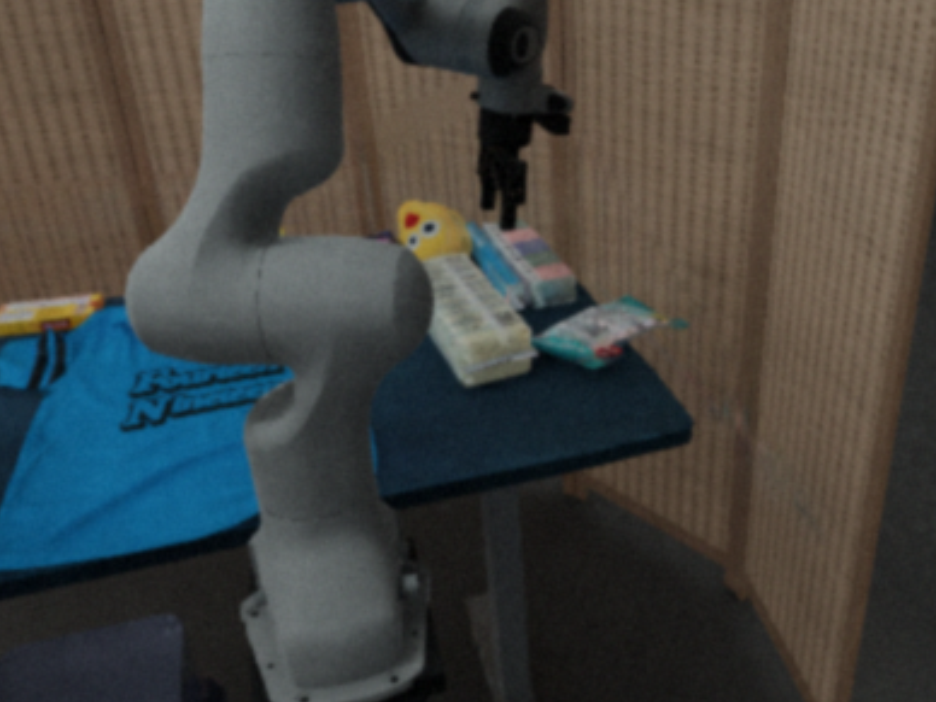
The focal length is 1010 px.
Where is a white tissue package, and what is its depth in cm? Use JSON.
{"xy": [493, 334], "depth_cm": 139.2}
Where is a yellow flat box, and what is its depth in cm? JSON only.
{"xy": [6, 324], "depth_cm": 154.5}
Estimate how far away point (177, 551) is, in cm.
113.3
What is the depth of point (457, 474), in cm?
123.0
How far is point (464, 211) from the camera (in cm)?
222.7
